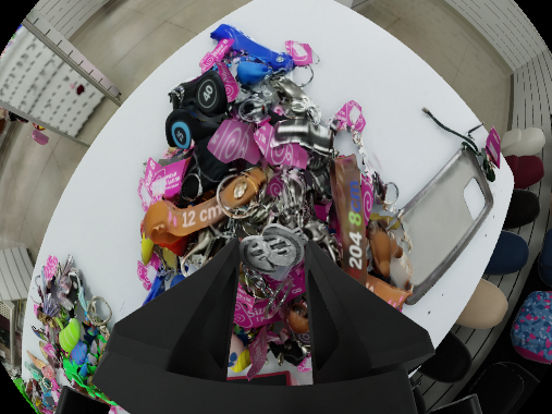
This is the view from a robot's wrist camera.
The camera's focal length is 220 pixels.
[INFO] closest between the brown charm near (387,248) and the silver keychain near (267,251): the silver keychain
[INFO] direct distance the brown charm near (387,248)–the silver keychain near (267,251): 0.08 m
[INFO] the spot at pixel (247,175) depth value: 0.14 m
[INFO] depth of the spot at pixel (206,163): 0.14 m
[INFO] the spot at pixel (223,100) depth: 0.16 m
